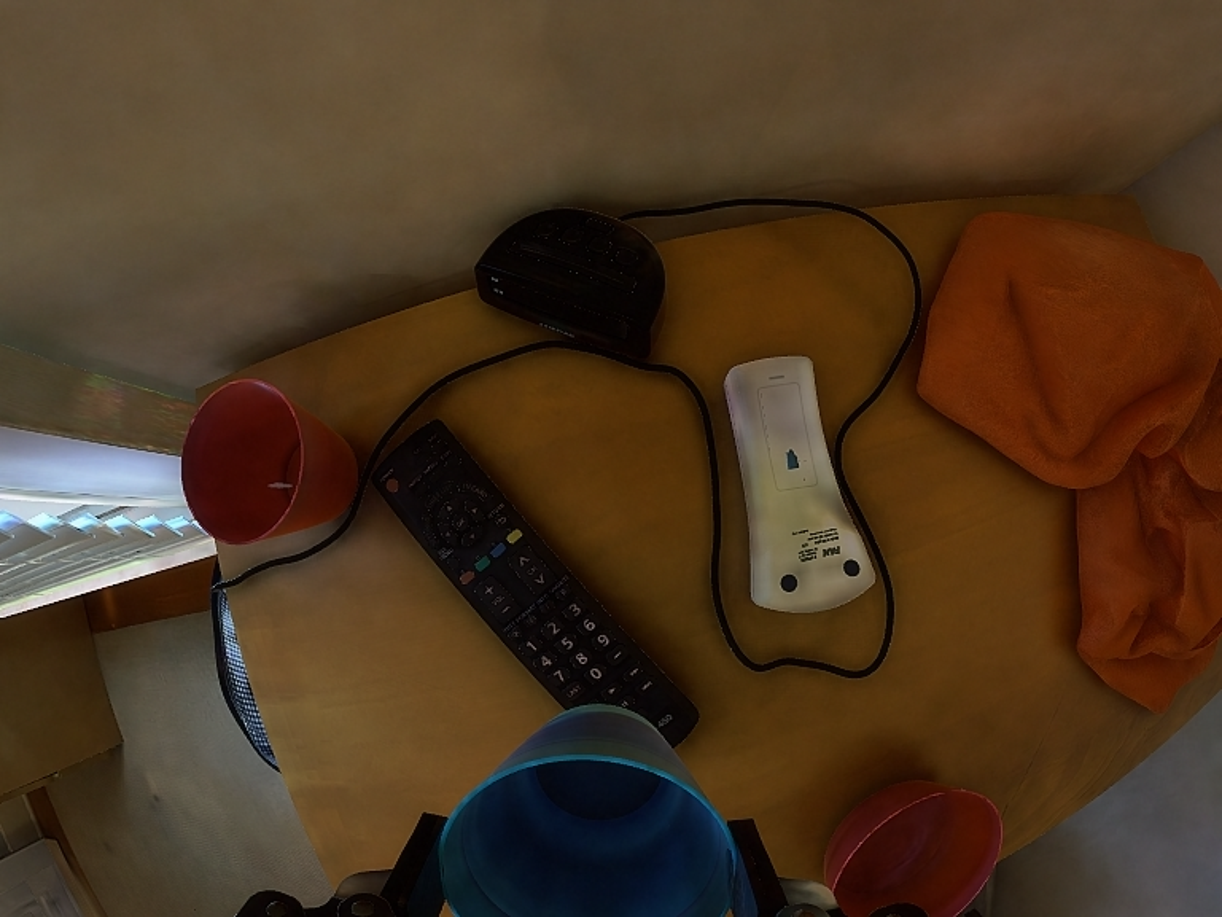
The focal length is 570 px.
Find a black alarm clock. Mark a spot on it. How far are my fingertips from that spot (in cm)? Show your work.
Where the fingertips would meet: pixel (589, 831), depth: about 13.7 cm
Black alarm clock: pixel (557, 287), depth: about 27.2 cm
Forward = object depth - fingertip depth = 27.2 - 13.7 = 13.5 cm
Right of the fingertips: about -2.0 cm
Down from the fingertips: about -19.1 cm
Straight-line distance = sqrt(forward^2 + right^2 + down^2) = sqrt(13.5^2 + (-2.0)^2 + (-19.1)^2) = 23.5 cm
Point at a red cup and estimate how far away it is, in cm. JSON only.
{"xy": [304, 468], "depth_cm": 22.4}
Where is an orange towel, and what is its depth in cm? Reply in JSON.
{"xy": [1132, 346], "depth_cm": 22.5}
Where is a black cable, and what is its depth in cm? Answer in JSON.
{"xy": [431, 390], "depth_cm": 30.1}
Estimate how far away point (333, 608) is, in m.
0.298
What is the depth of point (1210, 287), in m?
0.216
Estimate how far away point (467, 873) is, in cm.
12.8
